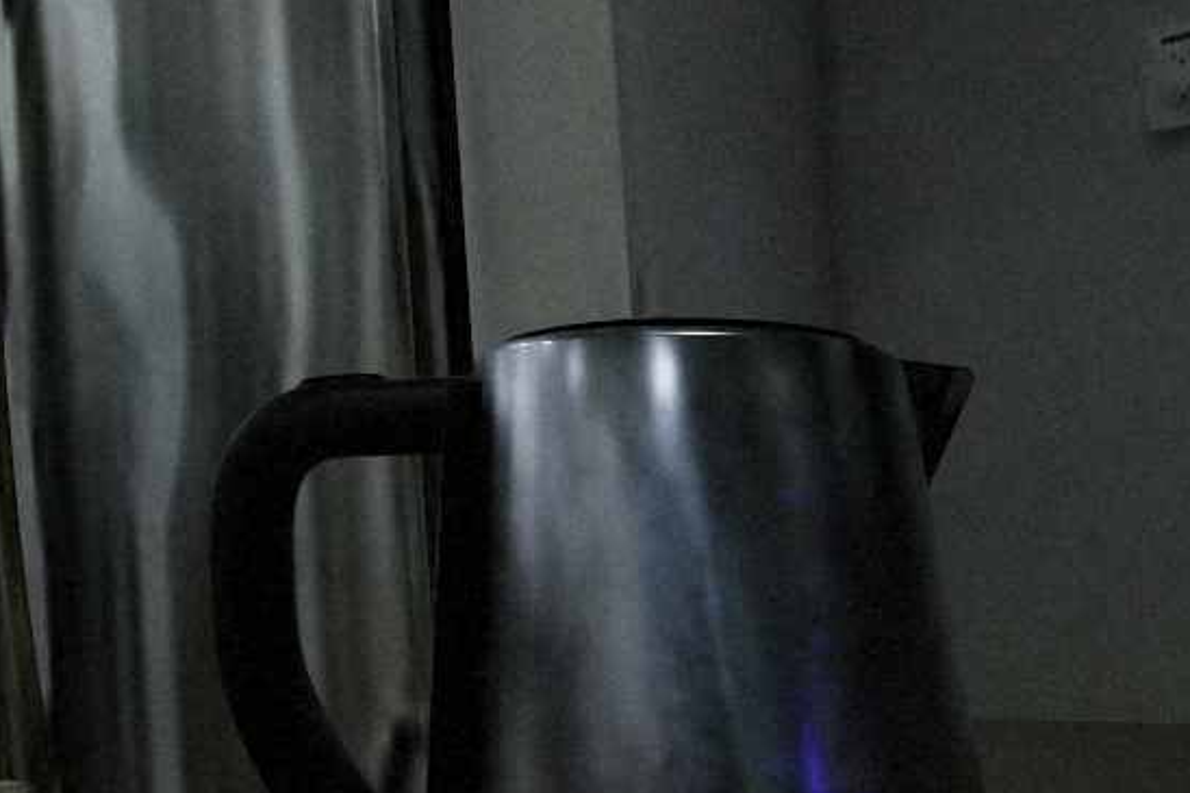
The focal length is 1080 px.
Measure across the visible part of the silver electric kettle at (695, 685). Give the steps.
Physical size ≈ 17.1 cm
Endpoints: (232, 717), (961, 667)
Size in pixels = √((961 - 232)² + (717 - 667)²) = 731 px
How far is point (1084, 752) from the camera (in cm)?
57.7
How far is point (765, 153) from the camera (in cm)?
105.4
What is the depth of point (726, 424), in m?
0.23
